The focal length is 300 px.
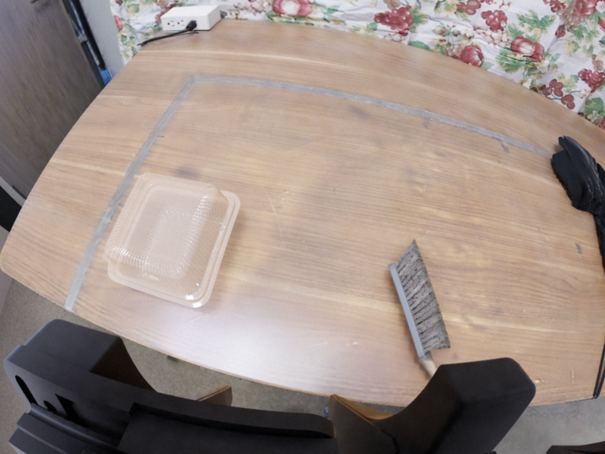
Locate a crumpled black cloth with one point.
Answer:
(593,185)

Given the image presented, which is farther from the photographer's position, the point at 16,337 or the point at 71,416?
the point at 16,337

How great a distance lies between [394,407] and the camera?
3.321 feet

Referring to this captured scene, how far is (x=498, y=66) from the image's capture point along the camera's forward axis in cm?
58.0

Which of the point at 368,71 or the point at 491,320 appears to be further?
the point at 368,71

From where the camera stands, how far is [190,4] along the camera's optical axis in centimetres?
62.3

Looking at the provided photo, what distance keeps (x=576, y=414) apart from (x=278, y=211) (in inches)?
44.44

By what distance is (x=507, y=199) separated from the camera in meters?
0.417

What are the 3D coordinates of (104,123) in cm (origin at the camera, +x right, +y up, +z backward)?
(-37.1, 19.3, -46.2)

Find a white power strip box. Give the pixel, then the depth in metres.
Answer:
[201, 13], 0.574 metres

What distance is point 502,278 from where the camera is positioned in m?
0.355

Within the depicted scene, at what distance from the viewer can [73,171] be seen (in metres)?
0.411

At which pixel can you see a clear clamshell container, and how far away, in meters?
(171,216), 0.284 meters

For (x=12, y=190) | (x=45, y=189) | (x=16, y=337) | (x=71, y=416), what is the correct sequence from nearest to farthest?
(x=71, y=416) < (x=45, y=189) < (x=16, y=337) < (x=12, y=190)

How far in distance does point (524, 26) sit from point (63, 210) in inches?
39.31

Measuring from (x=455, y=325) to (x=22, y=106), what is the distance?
202.4 cm

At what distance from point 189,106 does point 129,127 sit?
0.375 feet

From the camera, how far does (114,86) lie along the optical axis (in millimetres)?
513

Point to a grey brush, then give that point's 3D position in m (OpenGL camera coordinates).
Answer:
(422,299), at (0.131, -0.079, -0.308)

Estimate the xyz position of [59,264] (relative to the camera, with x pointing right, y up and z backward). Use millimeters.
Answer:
(-351, -54, -338)

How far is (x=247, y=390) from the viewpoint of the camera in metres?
1.032
